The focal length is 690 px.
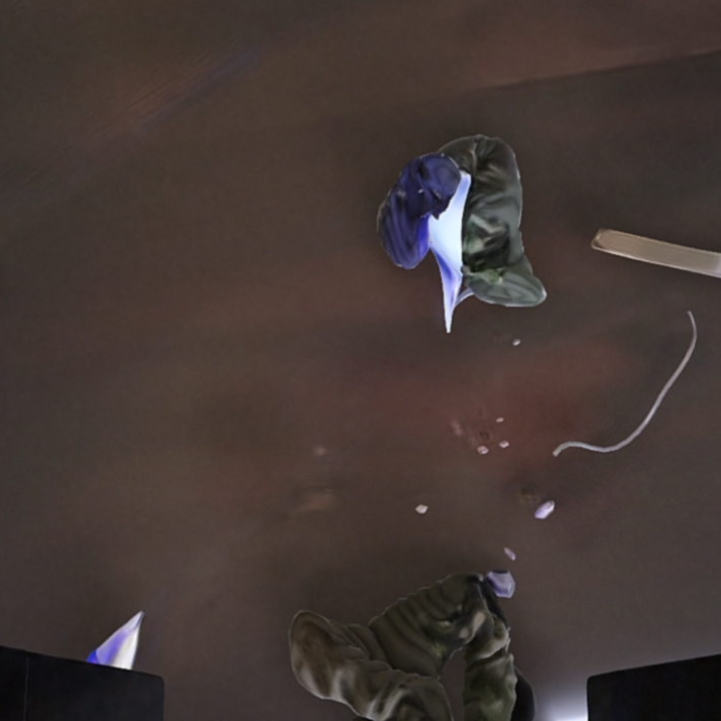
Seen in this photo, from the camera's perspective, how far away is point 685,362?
0.19 metres

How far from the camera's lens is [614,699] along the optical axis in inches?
4.84

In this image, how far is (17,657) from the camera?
0.09 m

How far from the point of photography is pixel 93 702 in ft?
0.35

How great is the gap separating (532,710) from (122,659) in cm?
11.5

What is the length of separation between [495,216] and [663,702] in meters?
0.12

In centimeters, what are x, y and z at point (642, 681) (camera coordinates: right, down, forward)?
(4.7, 5.3, 11.4)

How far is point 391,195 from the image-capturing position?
177mm

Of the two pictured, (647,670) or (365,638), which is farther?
(365,638)

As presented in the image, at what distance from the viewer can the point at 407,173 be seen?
0.561 feet

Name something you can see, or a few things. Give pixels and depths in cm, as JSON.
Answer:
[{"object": "white thread", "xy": [603, 449], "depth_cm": 19.0}, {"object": "thin flat strip", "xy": [629, 250], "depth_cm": 18.8}]

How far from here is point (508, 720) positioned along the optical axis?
0.18 meters

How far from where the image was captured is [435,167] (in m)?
0.17

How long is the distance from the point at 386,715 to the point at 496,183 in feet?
0.44

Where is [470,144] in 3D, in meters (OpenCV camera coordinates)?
(0.028, -0.056, 0.179)

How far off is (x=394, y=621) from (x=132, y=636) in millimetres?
73

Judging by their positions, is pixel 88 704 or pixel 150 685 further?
pixel 150 685

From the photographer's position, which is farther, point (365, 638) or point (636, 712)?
point (365, 638)
